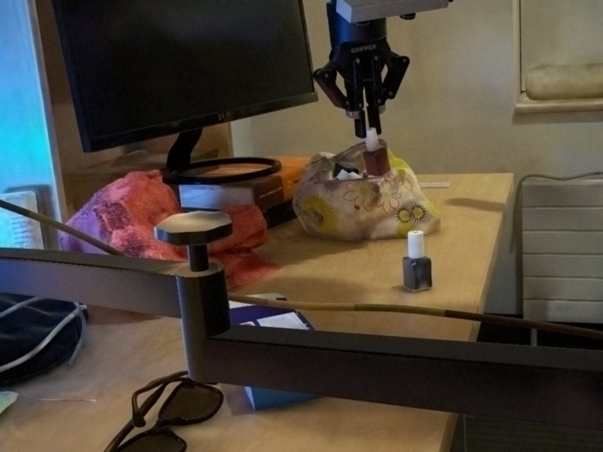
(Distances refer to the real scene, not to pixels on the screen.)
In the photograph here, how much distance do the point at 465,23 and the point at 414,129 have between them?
0.36m

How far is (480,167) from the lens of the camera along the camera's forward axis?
2.43 meters

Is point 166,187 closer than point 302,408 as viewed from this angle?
No

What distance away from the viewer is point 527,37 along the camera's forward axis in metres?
2.65

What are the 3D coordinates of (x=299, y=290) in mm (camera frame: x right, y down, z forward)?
(-3, 74, 900)

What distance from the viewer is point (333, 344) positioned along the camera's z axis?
0.32 meters

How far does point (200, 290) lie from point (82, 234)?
0.12 metres

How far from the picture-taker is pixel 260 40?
1.33 m

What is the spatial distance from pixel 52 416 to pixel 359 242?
54.4 cm

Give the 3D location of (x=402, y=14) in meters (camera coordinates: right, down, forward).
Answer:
(0.118, -0.248, 0.909)

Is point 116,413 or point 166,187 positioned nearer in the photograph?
point 116,413

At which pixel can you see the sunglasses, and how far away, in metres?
(178, 407), 0.630 metres

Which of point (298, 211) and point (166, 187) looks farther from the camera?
point (298, 211)

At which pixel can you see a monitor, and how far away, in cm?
(112, 38), 107.5 cm

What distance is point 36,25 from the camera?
1.01 m

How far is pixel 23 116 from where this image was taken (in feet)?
3.41

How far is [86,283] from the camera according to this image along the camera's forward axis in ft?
1.31

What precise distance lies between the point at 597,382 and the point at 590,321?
2.27 metres

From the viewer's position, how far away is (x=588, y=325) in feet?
8.03
